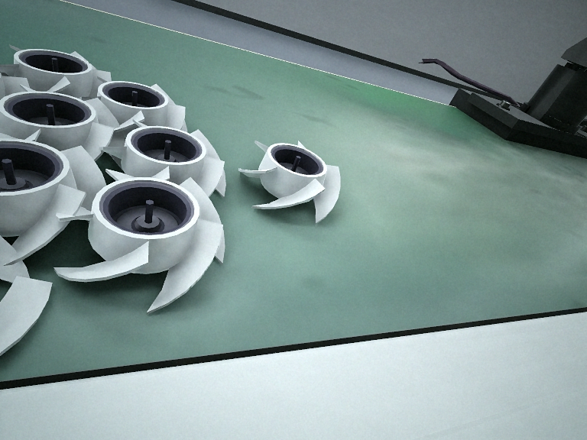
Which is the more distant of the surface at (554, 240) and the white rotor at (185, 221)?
surface at (554, 240)
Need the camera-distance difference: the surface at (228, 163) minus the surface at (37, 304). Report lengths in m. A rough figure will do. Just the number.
0.07
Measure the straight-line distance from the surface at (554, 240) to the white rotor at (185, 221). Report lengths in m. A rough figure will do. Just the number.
0.21
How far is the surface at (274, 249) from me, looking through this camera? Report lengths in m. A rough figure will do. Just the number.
0.11
